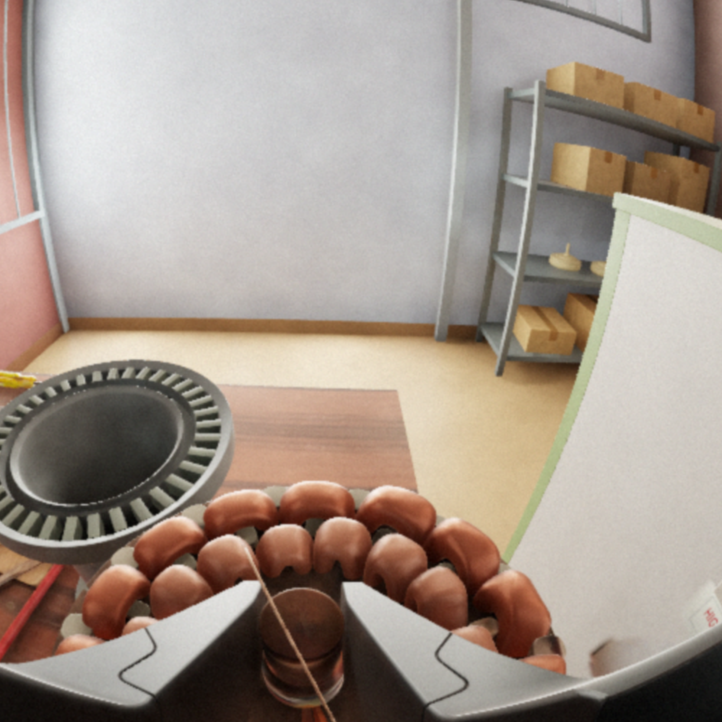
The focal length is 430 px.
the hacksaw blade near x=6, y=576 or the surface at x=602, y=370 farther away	surface at x=602, y=370
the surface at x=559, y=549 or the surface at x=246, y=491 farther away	surface at x=559, y=549
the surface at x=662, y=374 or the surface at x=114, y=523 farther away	surface at x=662, y=374
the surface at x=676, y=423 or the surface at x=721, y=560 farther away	surface at x=676, y=423
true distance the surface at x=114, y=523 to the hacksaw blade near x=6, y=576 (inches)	10.2
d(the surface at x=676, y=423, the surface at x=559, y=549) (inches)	14.9
